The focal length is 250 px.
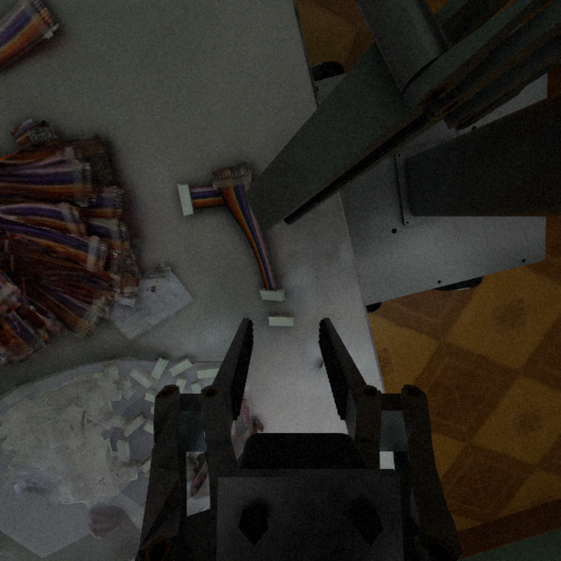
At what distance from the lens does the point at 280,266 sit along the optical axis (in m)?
0.208

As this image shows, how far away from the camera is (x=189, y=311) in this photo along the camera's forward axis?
8.44 inches

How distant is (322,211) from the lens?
0.651 feet

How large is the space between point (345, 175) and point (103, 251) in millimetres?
172

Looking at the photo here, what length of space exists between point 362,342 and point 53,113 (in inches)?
11.52

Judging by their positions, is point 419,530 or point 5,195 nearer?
point 419,530

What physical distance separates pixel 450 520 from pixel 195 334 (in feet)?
0.639

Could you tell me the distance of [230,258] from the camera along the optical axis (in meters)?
0.205

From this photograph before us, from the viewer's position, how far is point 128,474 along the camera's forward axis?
24.3 centimetres

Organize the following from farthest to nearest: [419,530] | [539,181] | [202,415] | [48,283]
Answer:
[539,181]
[48,283]
[202,415]
[419,530]

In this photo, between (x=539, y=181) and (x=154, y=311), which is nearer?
(x=154, y=311)

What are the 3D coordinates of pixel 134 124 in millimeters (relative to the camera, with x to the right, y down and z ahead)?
(-103, -110, 179)

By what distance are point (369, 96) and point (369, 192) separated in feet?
1.983

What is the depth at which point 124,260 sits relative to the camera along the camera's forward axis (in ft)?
0.629

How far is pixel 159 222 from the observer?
19.6cm

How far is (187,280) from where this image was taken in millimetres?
208

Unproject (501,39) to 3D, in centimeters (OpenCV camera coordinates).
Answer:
(4.1, -4.5, 4.7)
